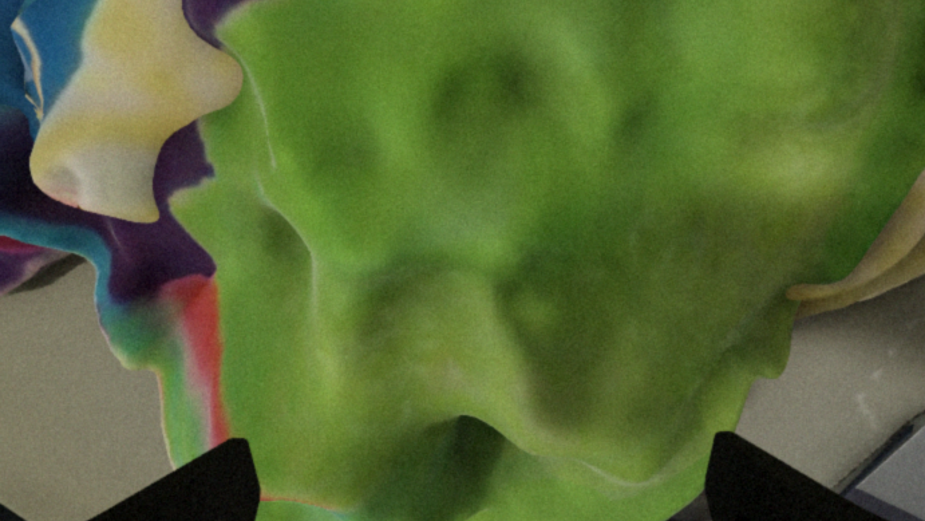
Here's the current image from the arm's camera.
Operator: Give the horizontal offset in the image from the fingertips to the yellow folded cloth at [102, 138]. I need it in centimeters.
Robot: left: 14
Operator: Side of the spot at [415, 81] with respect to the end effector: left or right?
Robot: left
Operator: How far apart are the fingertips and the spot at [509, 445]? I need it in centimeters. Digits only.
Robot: 17
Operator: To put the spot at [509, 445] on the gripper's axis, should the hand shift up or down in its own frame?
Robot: down
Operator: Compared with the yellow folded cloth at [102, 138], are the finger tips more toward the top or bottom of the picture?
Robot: bottom
